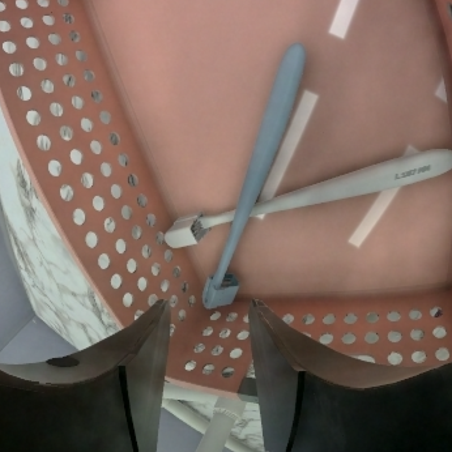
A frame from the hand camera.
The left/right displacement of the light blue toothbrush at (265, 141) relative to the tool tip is 2.8 centimetres right.
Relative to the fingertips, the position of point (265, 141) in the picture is higher.
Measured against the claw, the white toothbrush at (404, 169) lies right.
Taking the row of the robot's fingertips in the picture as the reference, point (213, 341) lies below it.
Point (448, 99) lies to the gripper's right.
